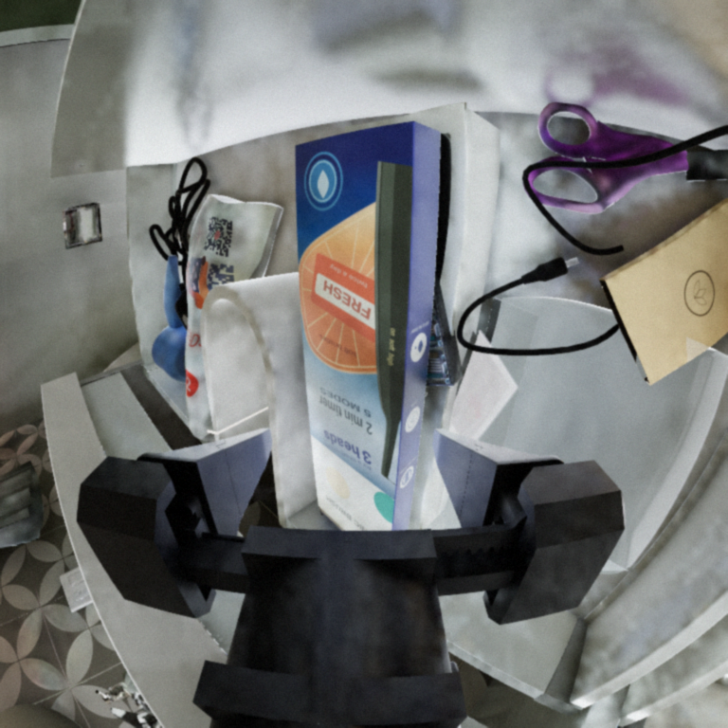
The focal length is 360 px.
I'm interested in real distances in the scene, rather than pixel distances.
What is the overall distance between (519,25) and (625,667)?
0.290 metres

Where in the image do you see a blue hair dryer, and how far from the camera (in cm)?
(169, 337), 44.0 cm

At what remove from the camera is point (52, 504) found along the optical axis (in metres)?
0.711

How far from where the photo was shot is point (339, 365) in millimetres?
202

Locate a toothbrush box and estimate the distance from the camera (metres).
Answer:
(380, 292), 0.160 metres

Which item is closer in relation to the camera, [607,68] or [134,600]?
[607,68]

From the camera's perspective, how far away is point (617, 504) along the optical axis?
0.086m

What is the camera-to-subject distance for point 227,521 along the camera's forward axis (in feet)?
0.426

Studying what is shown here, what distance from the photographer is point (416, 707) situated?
41 millimetres

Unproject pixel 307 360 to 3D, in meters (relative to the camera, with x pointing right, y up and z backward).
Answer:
(-0.036, 0.002, -0.229)

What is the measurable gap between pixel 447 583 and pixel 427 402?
116mm

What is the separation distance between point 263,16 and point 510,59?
0.087m

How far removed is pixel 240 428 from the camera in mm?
362

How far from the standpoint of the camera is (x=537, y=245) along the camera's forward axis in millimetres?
169

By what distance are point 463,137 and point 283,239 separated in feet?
0.678

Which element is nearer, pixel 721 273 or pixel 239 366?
pixel 721 273

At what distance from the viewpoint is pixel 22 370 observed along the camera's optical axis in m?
0.928

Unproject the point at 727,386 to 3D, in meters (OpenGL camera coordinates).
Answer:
(0.183, -0.011, -0.114)

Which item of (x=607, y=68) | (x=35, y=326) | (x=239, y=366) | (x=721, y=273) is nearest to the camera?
(x=607, y=68)
